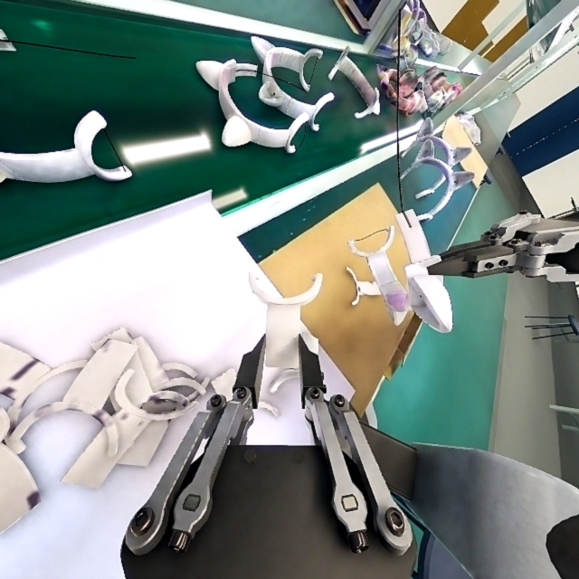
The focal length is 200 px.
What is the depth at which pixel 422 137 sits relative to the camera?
57.5 centimetres

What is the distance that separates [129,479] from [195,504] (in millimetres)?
187

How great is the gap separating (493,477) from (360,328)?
0.30 meters

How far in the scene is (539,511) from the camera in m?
0.27

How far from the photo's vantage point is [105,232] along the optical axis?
19.3 cm

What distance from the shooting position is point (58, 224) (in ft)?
0.67

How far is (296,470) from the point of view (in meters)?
0.08

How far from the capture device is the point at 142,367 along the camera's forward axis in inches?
7.10

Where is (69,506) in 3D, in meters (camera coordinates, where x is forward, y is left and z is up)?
(0.157, 0.175, -0.172)

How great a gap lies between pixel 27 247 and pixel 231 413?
0.26 metres

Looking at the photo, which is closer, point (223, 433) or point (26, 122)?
point (223, 433)

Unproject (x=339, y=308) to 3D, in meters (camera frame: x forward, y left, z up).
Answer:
(0.345, -0.088, -0.034)

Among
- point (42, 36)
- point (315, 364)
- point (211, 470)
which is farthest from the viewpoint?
point (42, 36)

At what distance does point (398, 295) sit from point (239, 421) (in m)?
0.26

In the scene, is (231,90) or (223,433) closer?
(223,433)

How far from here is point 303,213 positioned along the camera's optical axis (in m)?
0.37

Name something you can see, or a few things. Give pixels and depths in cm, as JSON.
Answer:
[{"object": "white curved-end strip", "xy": [137, 385], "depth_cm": 17.5}, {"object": "cat ear headband", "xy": [232, 132], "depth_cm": 31.8}]

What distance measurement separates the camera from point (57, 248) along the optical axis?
0.568 feet
